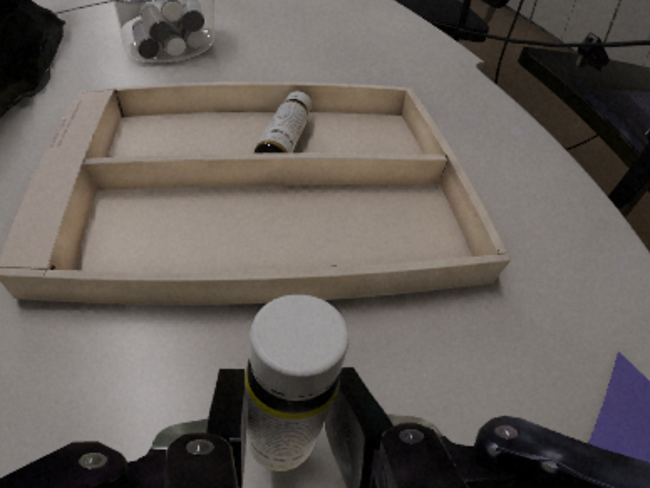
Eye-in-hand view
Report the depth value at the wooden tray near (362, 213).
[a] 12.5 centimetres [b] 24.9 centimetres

[b]

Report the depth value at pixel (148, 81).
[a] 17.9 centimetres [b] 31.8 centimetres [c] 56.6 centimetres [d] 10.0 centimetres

[b]

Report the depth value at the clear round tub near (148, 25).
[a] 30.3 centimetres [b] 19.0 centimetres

[a]

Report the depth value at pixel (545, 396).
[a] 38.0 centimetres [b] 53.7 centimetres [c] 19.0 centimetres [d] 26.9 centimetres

[c]

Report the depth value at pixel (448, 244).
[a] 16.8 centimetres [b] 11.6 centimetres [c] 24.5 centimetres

[c]

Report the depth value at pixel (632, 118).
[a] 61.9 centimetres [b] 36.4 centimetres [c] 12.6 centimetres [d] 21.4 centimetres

[b]

